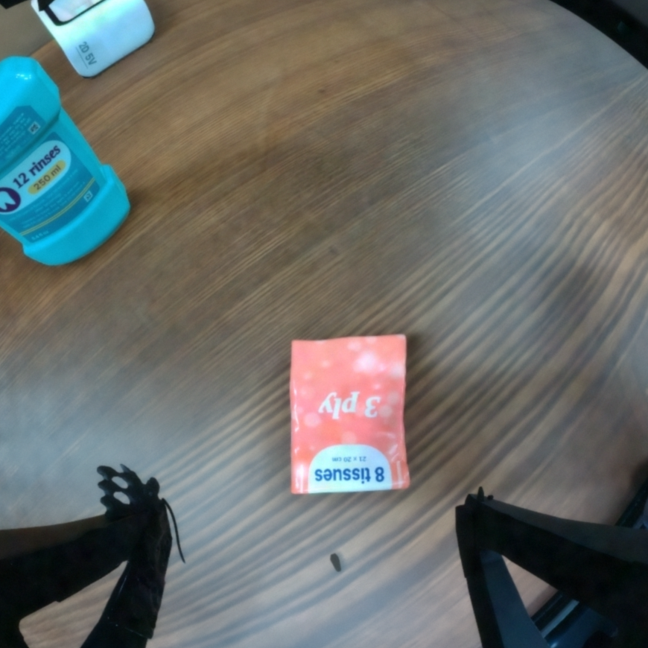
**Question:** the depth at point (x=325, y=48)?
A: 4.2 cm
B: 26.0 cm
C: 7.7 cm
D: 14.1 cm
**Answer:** B

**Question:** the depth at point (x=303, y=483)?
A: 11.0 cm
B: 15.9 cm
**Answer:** B

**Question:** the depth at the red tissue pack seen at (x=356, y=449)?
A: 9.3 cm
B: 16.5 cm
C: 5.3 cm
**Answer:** B

